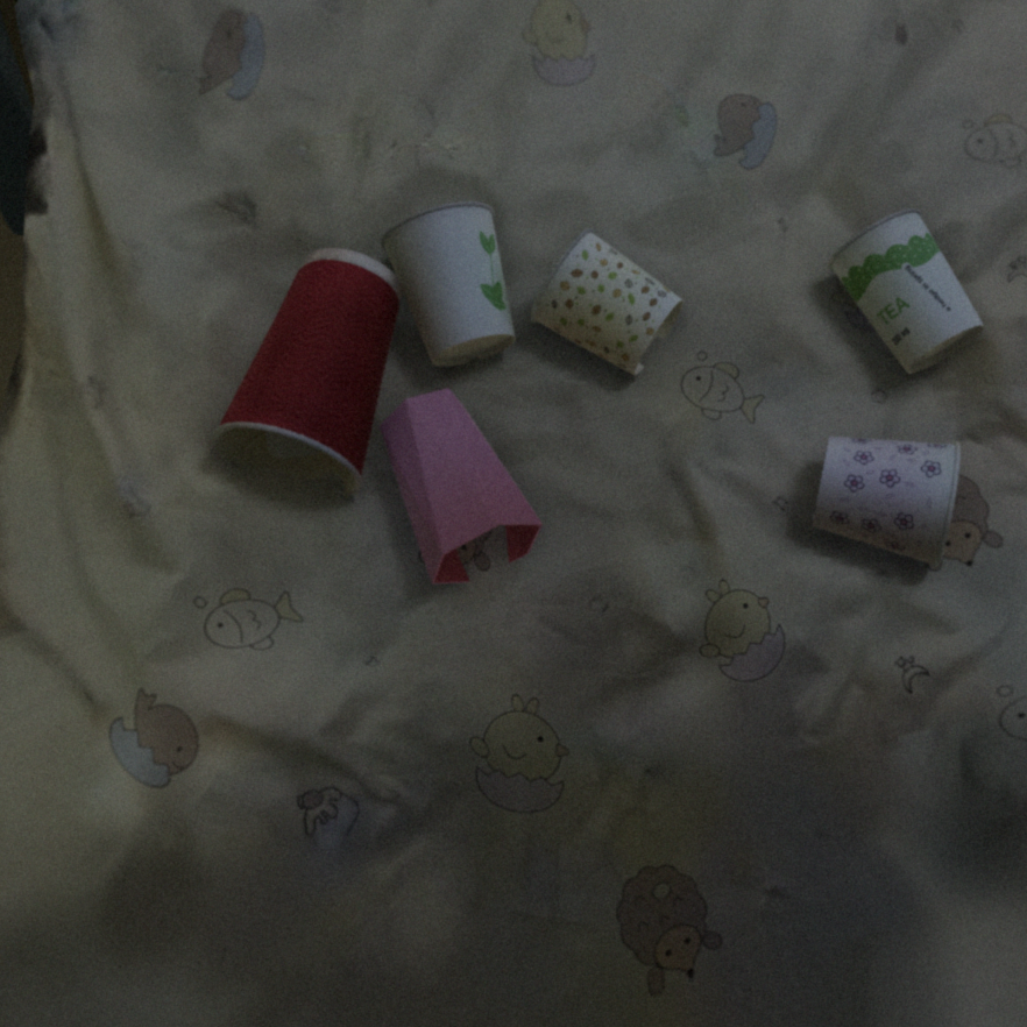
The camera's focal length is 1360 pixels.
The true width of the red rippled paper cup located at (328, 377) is 73 mm.
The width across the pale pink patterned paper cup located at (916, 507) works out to 72 mm.
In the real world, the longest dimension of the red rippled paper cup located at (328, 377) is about 140 mm.
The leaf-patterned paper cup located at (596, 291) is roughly 72 mm across.
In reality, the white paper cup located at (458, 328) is 60 mm wide.
